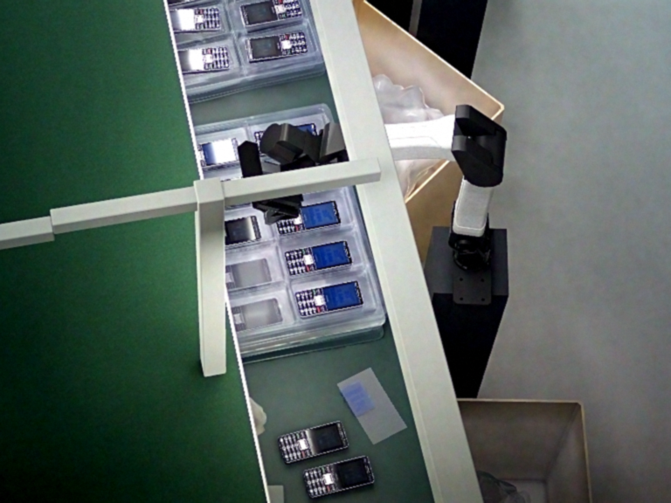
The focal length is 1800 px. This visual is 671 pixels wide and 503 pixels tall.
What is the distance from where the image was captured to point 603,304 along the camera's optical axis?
418.8 cm

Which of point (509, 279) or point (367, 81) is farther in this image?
point (509, 279)

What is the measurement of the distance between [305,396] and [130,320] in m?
0.530

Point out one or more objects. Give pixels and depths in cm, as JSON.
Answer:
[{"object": "clear tray", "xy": [292, 340], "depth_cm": 322.7}, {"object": "film sheet", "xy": [390, 418], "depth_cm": 321.1}]

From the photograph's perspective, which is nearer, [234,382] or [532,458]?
[234,382]

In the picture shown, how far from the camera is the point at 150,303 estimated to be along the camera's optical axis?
2806mm

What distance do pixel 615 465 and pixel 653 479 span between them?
88 mm

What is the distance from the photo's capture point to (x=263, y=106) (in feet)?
11.471

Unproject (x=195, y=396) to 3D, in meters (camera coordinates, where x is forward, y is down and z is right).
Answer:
(2.739, 0.220, -0.213)

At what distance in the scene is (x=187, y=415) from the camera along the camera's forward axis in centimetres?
272.4

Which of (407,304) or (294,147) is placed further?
(294,147)

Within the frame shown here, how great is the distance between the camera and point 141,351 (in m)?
2.768

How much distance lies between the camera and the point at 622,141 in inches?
172.93

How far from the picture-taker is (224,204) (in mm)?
2279

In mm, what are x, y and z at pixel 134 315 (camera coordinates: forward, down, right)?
(2795, 100, -311)

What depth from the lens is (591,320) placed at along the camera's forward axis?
4167 mm

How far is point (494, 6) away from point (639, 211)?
66.6 centimetres

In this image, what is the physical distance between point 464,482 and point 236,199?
463 mm
